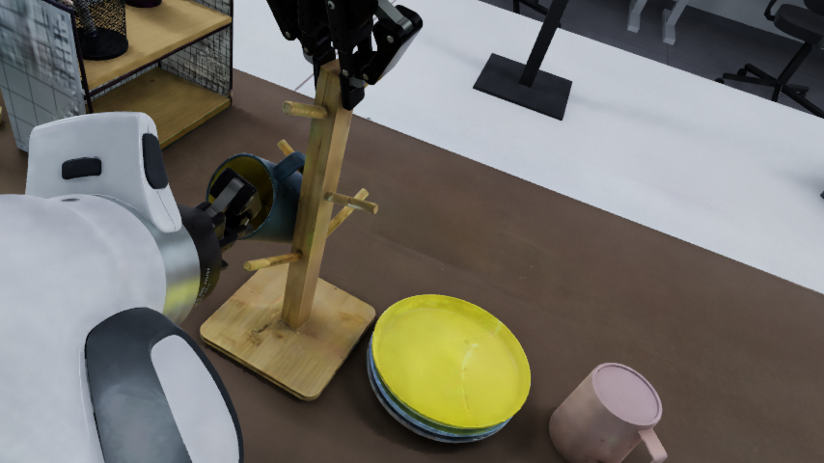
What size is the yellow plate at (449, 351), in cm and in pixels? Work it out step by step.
Real size ~ 18.7 cm
Opposite edges: (375, 324), (525, 399)
Size in the image = sqrt((525 - 375)**2 + (399 - 324)**2) = 168 px
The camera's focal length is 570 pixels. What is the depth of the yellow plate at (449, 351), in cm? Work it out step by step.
Distance from the camera = focal length * real size / size in the image = 570 * 18.7 / 168 = 63.4 cm
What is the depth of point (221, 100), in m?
0.980
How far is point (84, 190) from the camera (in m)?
0.298
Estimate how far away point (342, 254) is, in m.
0.799
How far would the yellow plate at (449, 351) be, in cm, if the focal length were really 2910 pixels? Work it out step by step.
Distance from the camera = focal length * real size / size in the image = 2910 * 18.7 / 168 = 323.9 cm
